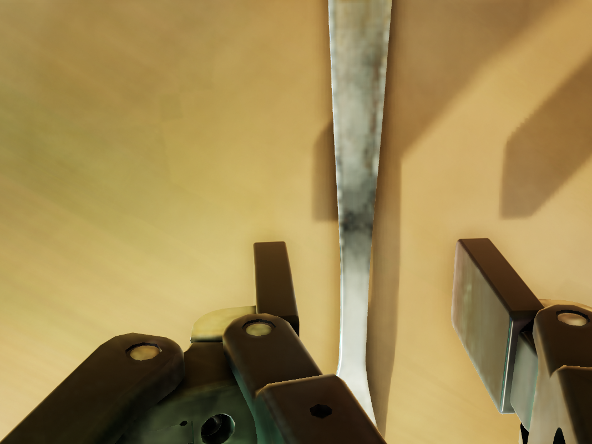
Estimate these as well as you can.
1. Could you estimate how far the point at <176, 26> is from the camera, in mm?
168
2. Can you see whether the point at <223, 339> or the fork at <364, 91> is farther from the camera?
fork at <364, 91>
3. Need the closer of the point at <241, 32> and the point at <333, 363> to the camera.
point at <241, 32>
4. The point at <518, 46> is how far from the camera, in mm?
174
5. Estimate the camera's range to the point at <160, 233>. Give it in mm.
185
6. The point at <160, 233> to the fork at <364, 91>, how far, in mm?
60
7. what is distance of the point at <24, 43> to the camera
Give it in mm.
167
